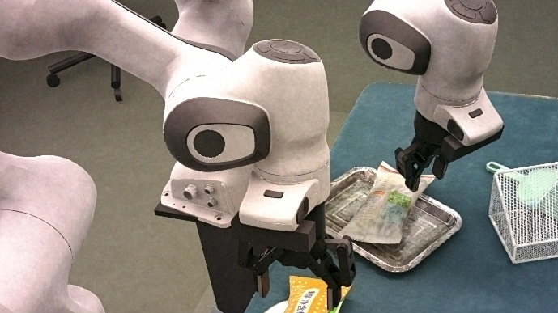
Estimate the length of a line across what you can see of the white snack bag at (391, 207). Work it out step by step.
True span: about 8.5 cm
Opposite edges: (367, 194), (408, 216)
Apparent span = sqrt((408 - 367)^2 + (216 - 194)^2) = 47 px
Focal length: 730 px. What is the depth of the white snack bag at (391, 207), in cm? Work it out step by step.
Depth = focal length * true span / apparent span = 730 * 8.5 / 47 = 132.0 cm
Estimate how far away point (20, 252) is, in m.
0.737
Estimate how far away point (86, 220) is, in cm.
83.8
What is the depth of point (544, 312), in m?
1.103
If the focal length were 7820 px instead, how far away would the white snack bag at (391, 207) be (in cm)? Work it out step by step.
Depth = focal length * true span / apparent span = 7820 * 8.5 / 47 = 1414.3 cm
